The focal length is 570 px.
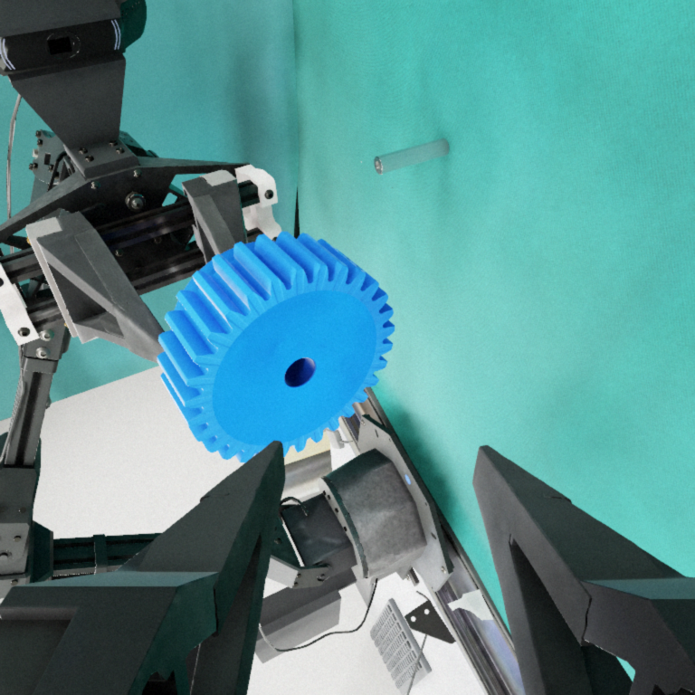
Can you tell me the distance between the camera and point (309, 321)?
0.729 feet

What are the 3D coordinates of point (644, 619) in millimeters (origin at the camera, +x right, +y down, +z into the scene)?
(41, 38, 80)

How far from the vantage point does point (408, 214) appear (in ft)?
1.61

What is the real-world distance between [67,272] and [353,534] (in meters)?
0.44

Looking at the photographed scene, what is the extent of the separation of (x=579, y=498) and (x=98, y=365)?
2.376 feet

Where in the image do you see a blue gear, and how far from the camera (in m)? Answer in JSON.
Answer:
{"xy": [263, 371], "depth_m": 0.223}

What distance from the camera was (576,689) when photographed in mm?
111

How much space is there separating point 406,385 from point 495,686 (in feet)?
1.26

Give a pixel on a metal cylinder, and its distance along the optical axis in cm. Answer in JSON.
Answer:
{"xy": [395, 159], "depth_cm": 38.5}

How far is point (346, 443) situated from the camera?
43.29 inches

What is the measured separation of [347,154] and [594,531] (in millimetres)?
511

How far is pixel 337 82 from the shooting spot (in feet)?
1.74

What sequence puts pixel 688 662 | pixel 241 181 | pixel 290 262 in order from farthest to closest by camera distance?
pixel 241 181 → pixel 290 262 → pixel 688 662

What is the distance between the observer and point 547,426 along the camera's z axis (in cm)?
40.6

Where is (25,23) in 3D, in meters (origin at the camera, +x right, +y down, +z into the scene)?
(-0.142, -0.143, 0.253)

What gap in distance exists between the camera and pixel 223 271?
0.21 m

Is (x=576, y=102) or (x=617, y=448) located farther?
(x=617, y=448)

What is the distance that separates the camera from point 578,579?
98mm

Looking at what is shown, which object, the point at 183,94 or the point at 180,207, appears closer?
the point at 180,207
